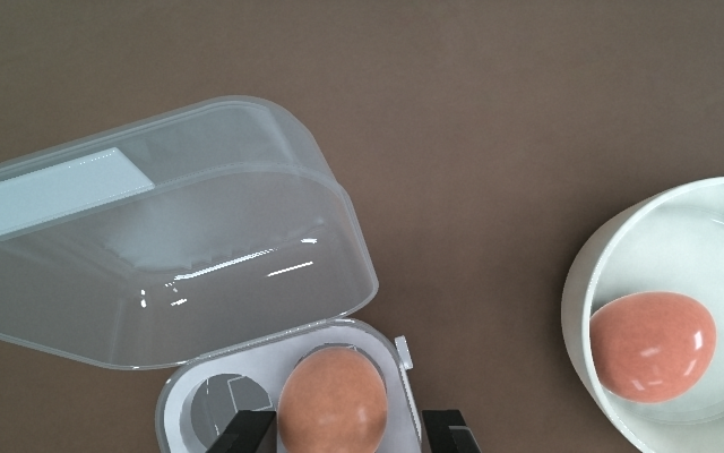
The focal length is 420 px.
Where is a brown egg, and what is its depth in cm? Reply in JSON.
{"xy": [319, 409], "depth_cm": 13.8}
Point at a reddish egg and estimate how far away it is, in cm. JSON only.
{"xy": [673, 334], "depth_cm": 15.9}
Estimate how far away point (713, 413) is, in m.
0.20
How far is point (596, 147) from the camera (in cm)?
20.3
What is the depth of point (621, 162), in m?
0.20
